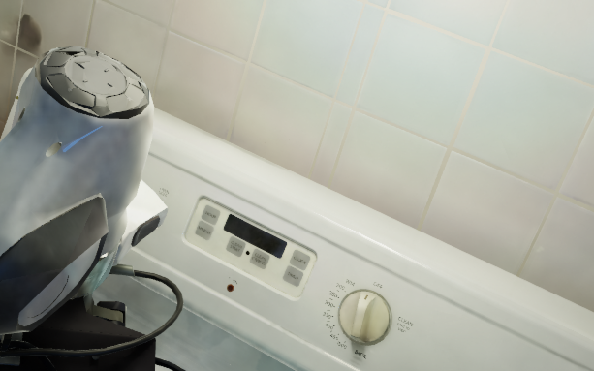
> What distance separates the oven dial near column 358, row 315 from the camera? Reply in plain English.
86.6 centimetres or so.
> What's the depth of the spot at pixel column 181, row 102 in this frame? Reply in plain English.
Around 104.6 centimetres.
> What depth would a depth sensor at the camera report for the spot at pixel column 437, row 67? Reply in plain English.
The depth is 89.8 centimetres.
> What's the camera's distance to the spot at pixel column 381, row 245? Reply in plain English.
It's about 88.1 centimetres away.
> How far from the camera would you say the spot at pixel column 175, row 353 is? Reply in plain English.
I'd say 103.6 centimetres.
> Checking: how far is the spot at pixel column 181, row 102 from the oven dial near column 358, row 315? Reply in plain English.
Looks like 34.9 centimetres.
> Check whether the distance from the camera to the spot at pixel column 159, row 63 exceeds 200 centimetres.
No
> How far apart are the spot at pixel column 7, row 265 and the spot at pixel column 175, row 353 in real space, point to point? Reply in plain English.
It comes to 60.4 centimetres.
